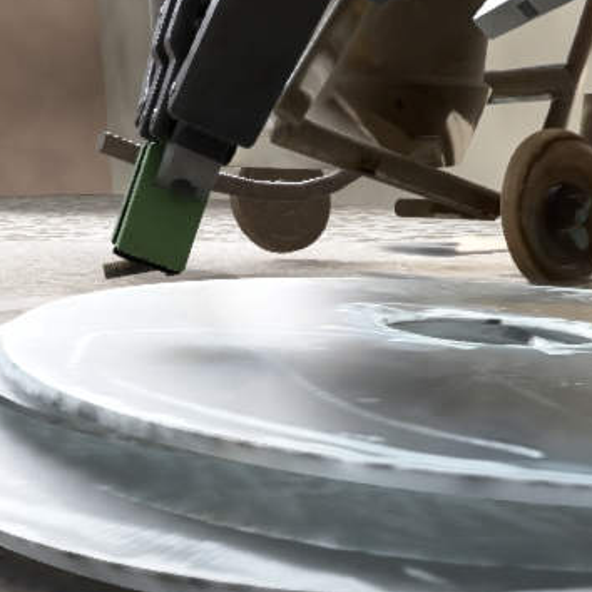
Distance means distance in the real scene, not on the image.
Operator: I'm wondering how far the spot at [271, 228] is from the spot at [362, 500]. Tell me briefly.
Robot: roughly 136.8 cm
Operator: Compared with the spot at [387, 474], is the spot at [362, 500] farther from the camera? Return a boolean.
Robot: True
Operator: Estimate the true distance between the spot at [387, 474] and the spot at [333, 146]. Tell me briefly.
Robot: 76.8 cm or so.
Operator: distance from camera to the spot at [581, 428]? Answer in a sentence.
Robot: Its depth is about 19.5 cm.
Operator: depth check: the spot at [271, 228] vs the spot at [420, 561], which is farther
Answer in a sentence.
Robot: It would be the spot at [271, 228].
